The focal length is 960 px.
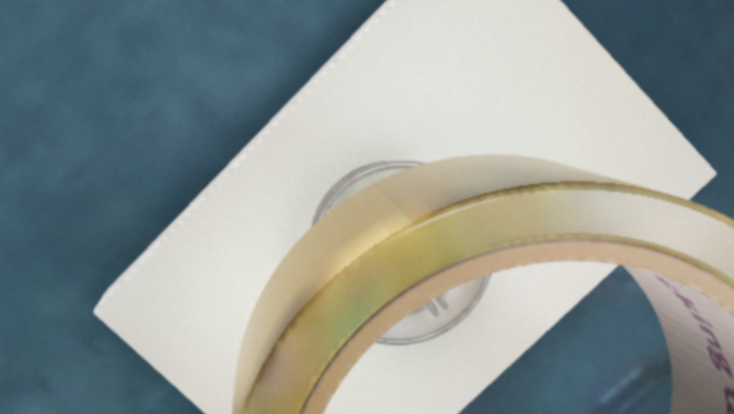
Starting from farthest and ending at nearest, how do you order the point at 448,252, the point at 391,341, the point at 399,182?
the point at 391,341 > the point at 399,182 > the point at 448,252

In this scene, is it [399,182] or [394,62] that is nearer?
[399,182]

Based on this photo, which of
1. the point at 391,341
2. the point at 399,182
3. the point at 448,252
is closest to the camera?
the point at 448,252

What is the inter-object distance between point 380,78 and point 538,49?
0.044 meters

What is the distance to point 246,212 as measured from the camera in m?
0.274

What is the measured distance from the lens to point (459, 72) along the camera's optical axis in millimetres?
276

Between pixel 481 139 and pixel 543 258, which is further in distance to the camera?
pixel 481 139

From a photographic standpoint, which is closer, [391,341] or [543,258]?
[543,258]

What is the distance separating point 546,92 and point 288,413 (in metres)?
0.167

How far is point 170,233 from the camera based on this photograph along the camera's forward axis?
27.3cm

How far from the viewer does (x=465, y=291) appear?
0.272 m

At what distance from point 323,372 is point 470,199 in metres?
0.032

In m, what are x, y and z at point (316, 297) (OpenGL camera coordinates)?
(-0.007, -0.013, -0.135)

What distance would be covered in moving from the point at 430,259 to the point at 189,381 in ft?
0.533

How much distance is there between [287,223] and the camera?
27.6 cm

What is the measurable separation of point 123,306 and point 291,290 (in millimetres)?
136

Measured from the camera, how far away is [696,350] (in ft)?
0.588

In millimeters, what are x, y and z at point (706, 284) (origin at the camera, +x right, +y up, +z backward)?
(47, -11, -140)

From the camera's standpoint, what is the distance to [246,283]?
0.909 ft

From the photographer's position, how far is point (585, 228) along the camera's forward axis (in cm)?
13.7

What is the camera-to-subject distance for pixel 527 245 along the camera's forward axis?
13.7 centimetres

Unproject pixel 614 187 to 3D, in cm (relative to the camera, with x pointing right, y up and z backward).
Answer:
(3.4, 0.2, -13.7)
